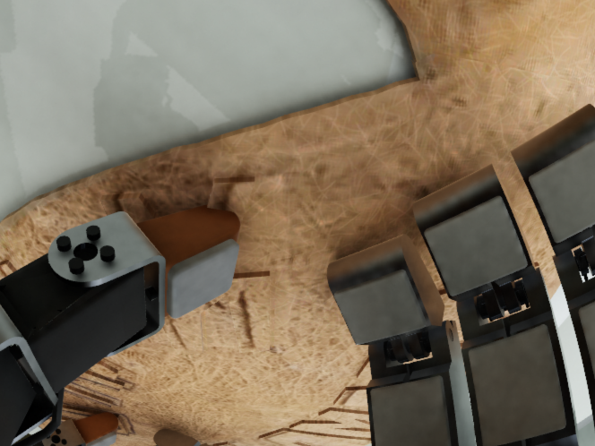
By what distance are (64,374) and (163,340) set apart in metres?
0.092

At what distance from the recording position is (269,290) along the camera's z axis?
0.146 m

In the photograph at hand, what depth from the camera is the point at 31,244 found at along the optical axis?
0.128 metres

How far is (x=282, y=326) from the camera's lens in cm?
16.7

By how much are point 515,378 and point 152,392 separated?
0.200 m

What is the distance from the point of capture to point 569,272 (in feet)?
0.310

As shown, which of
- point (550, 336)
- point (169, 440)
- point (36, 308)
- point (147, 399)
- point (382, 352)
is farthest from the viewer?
point (169, 440)

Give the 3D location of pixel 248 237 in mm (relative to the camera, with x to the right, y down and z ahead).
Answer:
(-17, 5, 131)

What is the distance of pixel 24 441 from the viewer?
0.248 feet

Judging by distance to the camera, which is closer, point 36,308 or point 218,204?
point 36,308

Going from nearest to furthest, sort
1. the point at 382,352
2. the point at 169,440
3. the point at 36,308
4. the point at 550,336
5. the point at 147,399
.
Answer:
the point at 36,308
the point at 550,336
the point at 382,352
the point at 147,399
the point at 169,440

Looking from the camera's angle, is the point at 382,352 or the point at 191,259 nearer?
the point at 191,259

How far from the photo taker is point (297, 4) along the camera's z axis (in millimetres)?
89

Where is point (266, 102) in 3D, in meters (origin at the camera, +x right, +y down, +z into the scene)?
(-0.009, -0.034, 0.106)

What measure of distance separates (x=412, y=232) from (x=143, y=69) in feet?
0.343

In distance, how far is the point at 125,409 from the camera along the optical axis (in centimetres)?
23.3

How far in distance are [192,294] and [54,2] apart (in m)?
0.094

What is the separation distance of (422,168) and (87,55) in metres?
0.108

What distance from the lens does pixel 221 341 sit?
17.4 cm

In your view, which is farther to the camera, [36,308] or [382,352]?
[382,352]

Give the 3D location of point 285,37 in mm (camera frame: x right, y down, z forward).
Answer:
(-3, -49, 94)

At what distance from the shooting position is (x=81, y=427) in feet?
0.696

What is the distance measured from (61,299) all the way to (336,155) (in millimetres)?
84
